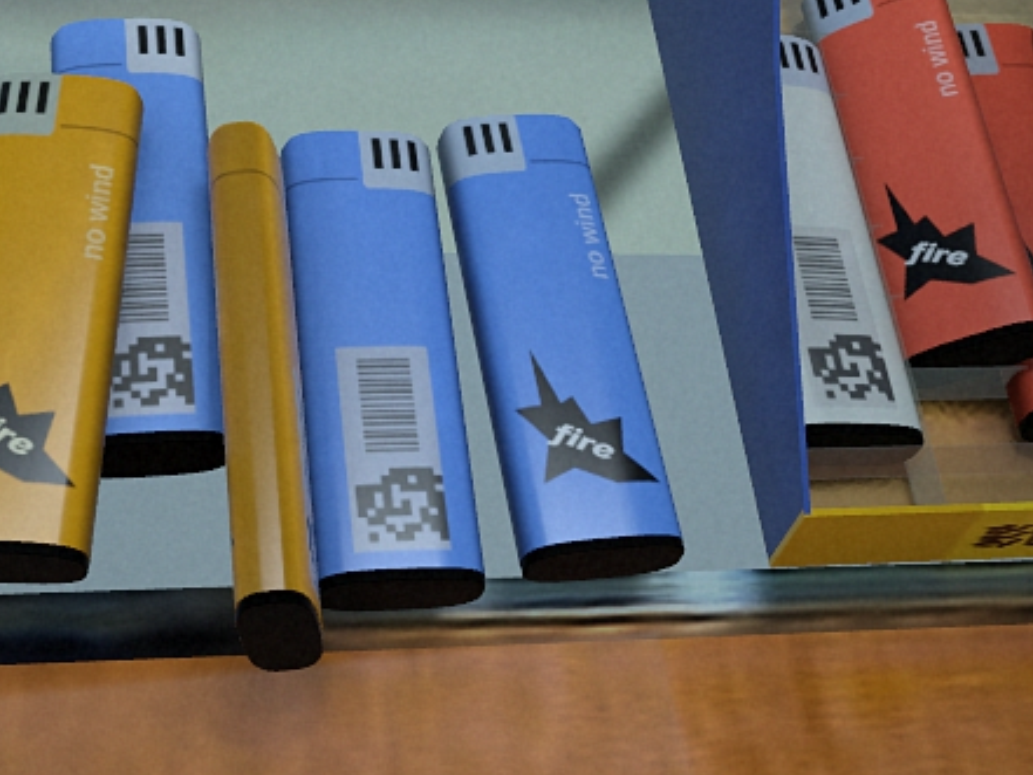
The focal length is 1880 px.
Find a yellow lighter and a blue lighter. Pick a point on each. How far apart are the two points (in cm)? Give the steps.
Yellow lighter: at (261, 609), depth ~ 24.8 cm
Blue lighter: at (525, 289), depth ~ 29.6 cm
Gap across the image ~ 5.7 cm
Depth gap = 29.6 - 24.8 = 4.8 cm
Straight-line distance = sqrt(gap across the image**2 + depth gap**2) = sqrt(5.7**2 + 4.8**2) = 7.5 cm
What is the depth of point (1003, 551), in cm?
29.3
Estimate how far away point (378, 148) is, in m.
0.306
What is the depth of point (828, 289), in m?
0.301
